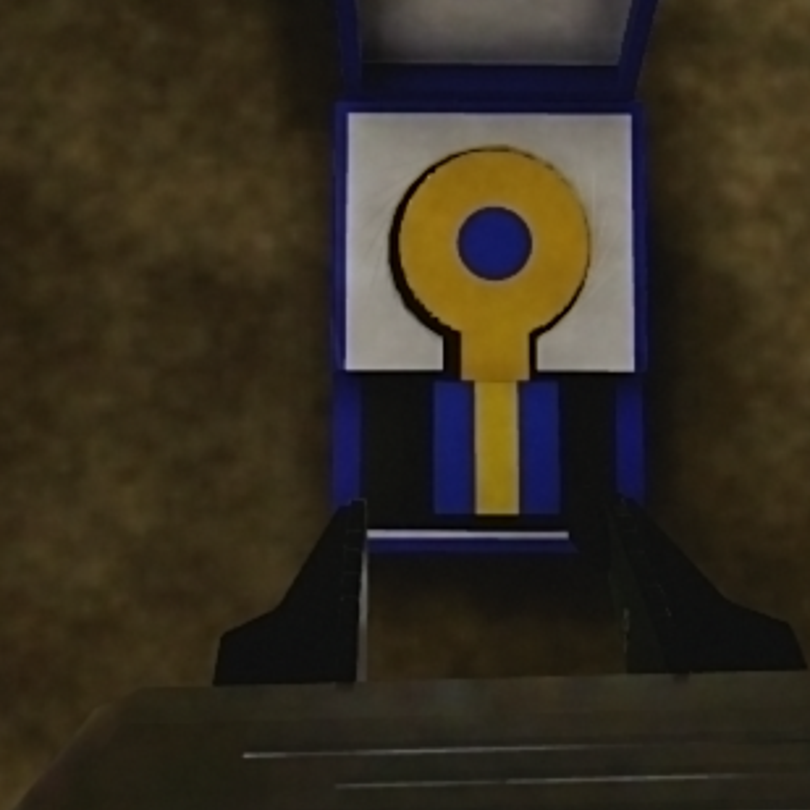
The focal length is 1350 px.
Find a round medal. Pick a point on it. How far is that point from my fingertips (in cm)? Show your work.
Where the fingertips would meet: pixel (483, 514), depth ≈ 17.3 cm
Round medal: pixel (501, 250), depth ≈ 19.8 cm
Forward = object depth - fingertip depth = 19.8 - 17.3 = 2.5 cm
Right of the fingertips ≈ 0.4 cm
Down from the fingertips ≈ -3.4 cm
Distance = √(forward² + right² + down²) = √(2.5² + 0.4² + (-3.4)²) = 4.2 cm
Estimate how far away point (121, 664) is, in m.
0.21
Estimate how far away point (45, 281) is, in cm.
22.2
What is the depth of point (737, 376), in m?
0.22
